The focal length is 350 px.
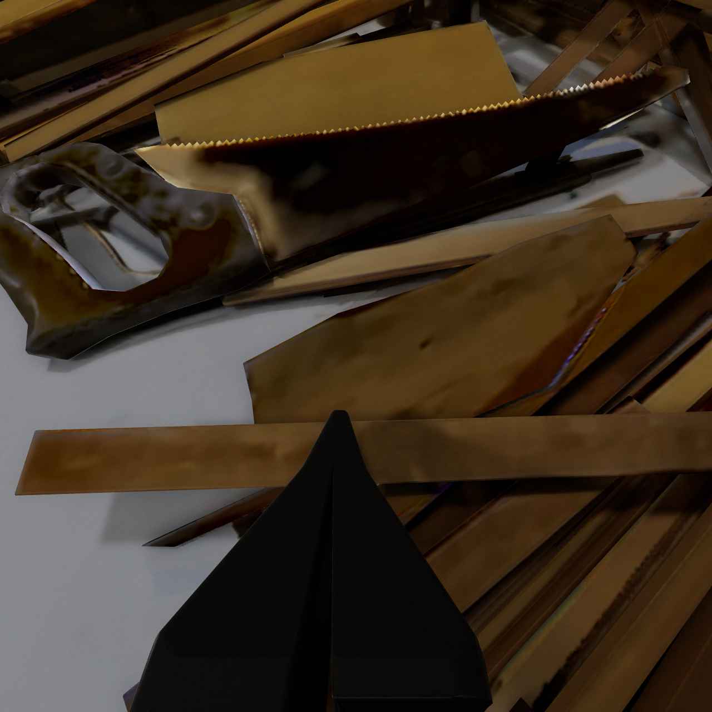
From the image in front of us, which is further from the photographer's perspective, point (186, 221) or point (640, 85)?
point (640, 85)

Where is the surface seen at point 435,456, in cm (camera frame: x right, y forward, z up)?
(3.0, 13.1, -3.8)

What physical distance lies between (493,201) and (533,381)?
0.14 m

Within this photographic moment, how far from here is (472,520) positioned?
13.8 centimetres

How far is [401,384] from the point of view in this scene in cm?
14.7

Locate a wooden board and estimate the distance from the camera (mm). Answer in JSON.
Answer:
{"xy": [538, 312], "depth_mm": 161}

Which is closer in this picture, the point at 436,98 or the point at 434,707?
the point at 434,707

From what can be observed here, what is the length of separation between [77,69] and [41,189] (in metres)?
0.21

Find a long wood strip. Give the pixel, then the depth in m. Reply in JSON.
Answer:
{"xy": [614, 448], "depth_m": 0.135}

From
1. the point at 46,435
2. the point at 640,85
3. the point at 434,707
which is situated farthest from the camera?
the point at 640,85

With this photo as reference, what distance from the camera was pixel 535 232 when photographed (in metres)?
0.20

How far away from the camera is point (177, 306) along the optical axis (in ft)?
0.64

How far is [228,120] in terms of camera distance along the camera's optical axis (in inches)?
8.88

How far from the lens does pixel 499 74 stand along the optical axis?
0.817ft

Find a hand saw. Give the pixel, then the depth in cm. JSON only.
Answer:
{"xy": [321, 185], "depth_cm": 20.2}

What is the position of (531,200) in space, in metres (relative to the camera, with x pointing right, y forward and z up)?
(0.120, 0.241, 0.107)

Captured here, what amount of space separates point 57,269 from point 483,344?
221 mm

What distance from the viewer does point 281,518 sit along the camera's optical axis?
0.07m

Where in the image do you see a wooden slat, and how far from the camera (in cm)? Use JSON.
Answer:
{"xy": [218, 50], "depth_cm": 22.6}

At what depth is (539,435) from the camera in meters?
0.14

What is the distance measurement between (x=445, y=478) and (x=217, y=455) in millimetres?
84
